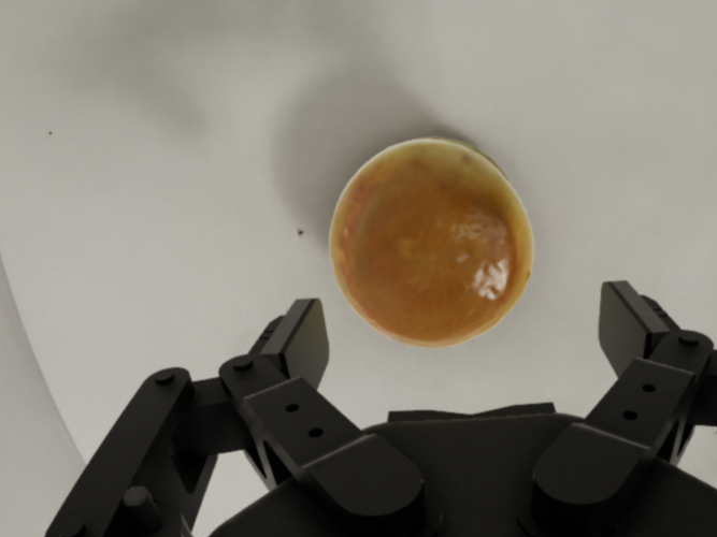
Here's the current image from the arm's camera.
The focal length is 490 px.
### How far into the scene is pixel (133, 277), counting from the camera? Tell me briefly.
27.7 centimetres or so.

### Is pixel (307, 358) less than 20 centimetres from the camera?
yes

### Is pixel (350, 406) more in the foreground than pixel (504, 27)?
no

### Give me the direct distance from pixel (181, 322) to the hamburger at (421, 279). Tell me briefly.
I get 16.6 centimetres.

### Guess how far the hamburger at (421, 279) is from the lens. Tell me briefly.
Around 18.1 centimetres.

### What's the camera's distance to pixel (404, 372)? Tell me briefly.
Looks like 26.9 centimetres.

